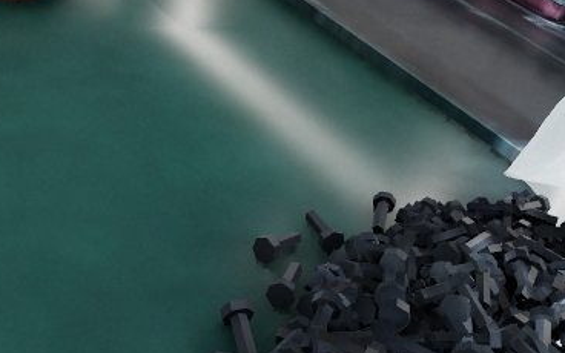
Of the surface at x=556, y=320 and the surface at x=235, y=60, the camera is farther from the surface at x=235, y=60.
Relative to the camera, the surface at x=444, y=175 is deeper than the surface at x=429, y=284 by 47mm.
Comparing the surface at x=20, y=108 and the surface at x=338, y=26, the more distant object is the surface at x=338, y=26.
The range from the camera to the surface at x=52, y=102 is 133mm.
